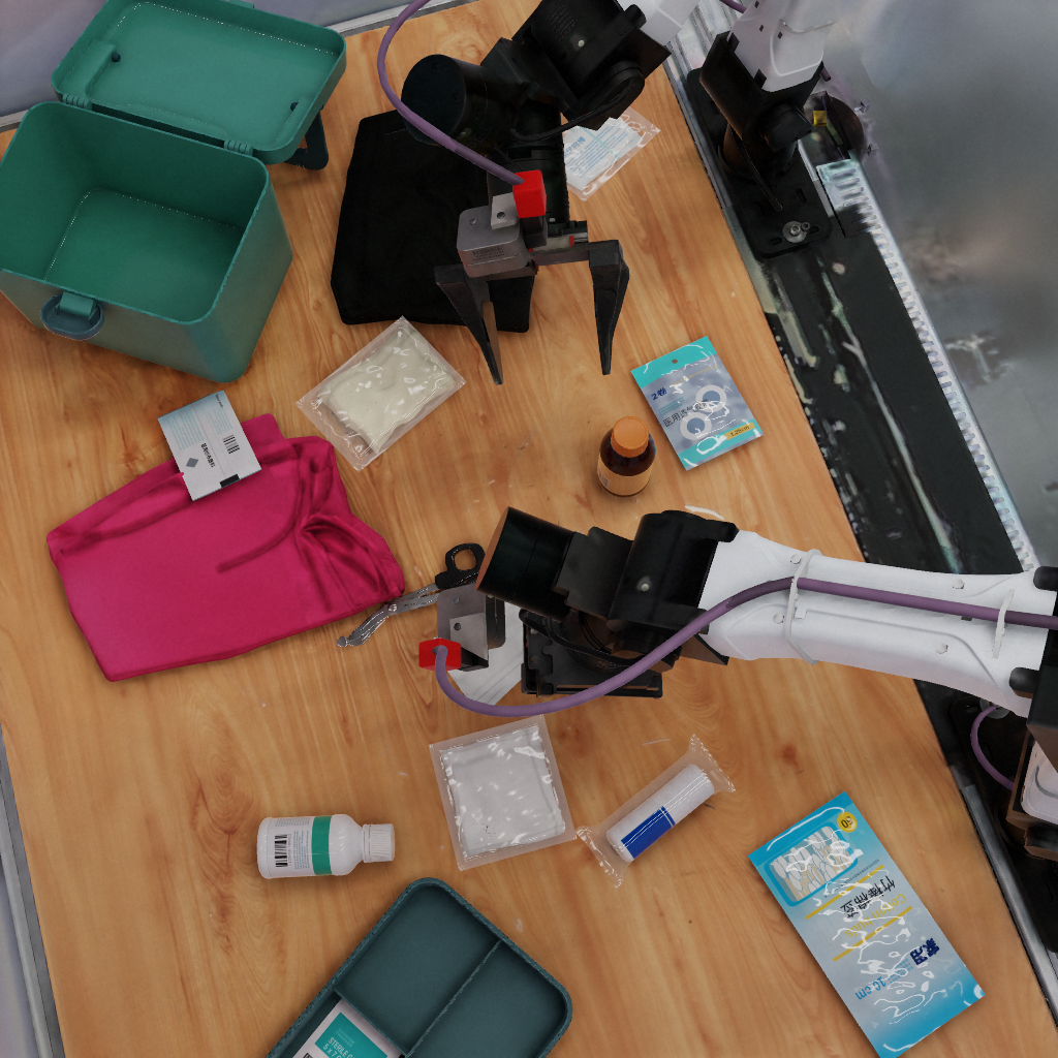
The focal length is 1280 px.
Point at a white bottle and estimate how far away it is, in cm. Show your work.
Location: (317, 849)
Opposite edges: (257, 848), (364, 843)
Apparent size = √((364 − 257)² + (848 − 843)²) = 107 px
Physical size ≈ 7.9 cm
Distance from the camera = focal length × physical size ÷ apparent size = 1280 × 7.9 ÷ 107 = 94.5 cm
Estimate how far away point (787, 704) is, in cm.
102.4
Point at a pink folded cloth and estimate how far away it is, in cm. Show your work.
Location: (129, 587)
Opposite edges: (81, 632), (347, 495)
Apparent size = √((347 − 81)² + (632 − 495)²) = 299 px
Physical size ≈ 23.9 cm
Distance from the camera = focal length × physical size ÷ apparent size = 1280 × 23.9 ÷ 299 = 102.3 cm
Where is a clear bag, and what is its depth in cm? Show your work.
Location: (391, 366)
Opposite edges: (326, 438), (434, 348)
Apparent size = √((434 − 326)² + (438 − 348)²) = 141 px
Physical size ≈ 12.1 cm
Distance from the camera = focal length × physical size ÷ apparent size = 1280 × 12.1 ÷ 141 = 109.8 cm
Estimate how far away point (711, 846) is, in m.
0.99
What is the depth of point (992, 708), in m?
1.00
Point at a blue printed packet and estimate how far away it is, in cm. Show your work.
Location: (831, 915)
Opposite edges: (816, 960), (916, 893)
Apparent size = √((916 − 816)² + (960 − 893)²) = 120 px
Physical size ≈ 9.2 cm
Distance from the camera = focal length × physical size ÷ apparent size = 1280 × 9.2 ÷ 120 = 98.1 cm
